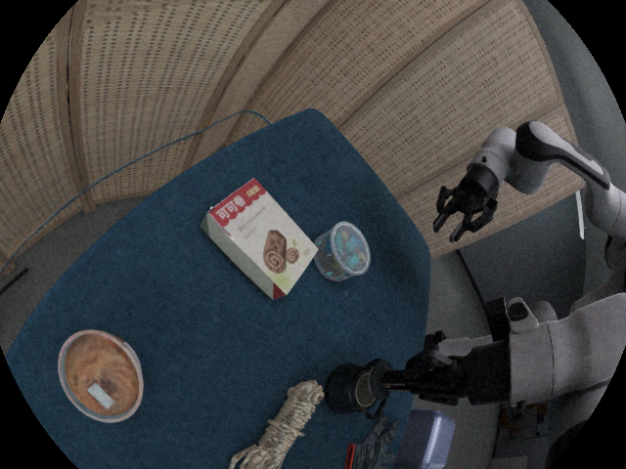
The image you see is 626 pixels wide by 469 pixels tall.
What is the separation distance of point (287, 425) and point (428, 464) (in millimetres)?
553

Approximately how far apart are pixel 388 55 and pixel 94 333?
1.095 m

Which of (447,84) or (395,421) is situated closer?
(395,421)

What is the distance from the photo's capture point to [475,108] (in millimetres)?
725

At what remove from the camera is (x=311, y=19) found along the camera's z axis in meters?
0.659

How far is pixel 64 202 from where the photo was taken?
0.484 meters

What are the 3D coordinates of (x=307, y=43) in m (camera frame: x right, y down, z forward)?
(-0.024, -0.845, 0.763)

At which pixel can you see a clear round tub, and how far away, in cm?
[329,261], 38.6 cm

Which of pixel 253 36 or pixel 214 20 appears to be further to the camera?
pixel 253 36

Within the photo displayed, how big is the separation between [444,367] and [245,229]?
0.296 meters

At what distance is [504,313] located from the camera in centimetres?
18.5

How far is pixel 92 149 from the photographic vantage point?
44.5 centimetres

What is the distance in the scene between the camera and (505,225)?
1001 mm

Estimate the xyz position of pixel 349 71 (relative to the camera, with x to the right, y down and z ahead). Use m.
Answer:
(0.156, -0.692, 0.793)

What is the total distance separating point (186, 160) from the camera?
0.803 metres

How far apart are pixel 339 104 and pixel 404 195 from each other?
0.619 m

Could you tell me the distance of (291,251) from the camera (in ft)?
1.077

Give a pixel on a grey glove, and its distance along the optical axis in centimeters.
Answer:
[370, 459], 28.0 centimeters

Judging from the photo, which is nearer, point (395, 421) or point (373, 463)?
point (373, 463)
